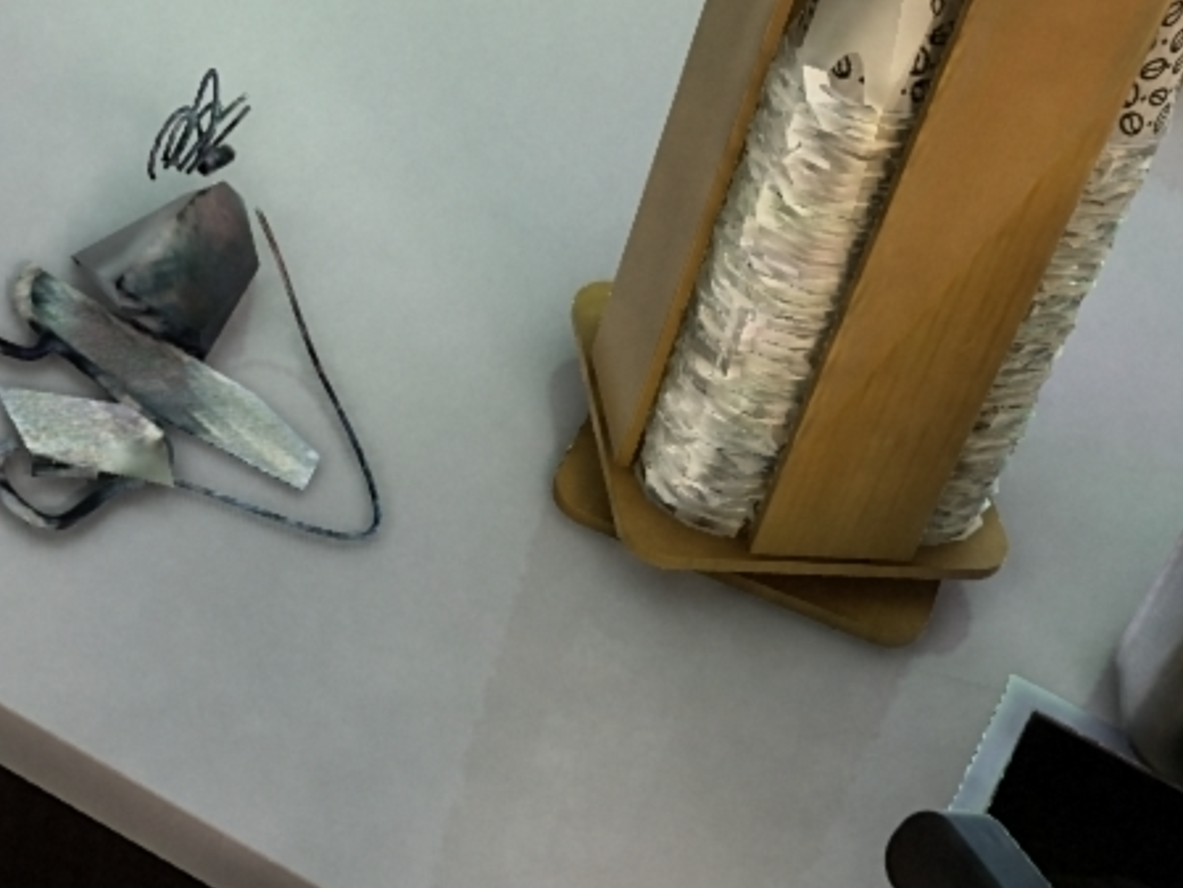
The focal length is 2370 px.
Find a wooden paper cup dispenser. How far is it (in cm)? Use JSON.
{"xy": [1047, 119], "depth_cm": 108.6}
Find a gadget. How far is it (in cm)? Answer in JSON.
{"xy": [143, 272], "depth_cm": 127.8}
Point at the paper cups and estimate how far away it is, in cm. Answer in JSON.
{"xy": [762, 309], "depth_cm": 115.9}
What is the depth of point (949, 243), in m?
1.127
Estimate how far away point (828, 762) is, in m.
1.205
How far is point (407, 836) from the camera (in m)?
1.106
